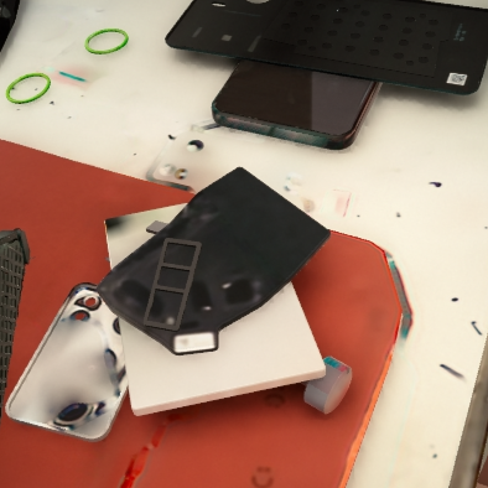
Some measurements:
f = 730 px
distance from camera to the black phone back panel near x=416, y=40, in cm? Estimated at 37.0 centimeters.
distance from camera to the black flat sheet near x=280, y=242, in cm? Estimated at 26.5 centimeters.
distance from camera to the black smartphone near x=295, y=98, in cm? Estimated at 35.0 centimeters.
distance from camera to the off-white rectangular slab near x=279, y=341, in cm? Estimated at 24.3 centimeters.
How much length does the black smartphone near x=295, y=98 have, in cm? 7.3 centimeters end to end.
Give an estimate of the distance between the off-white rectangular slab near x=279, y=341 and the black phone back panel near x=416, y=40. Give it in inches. Close to 8.1 inches.
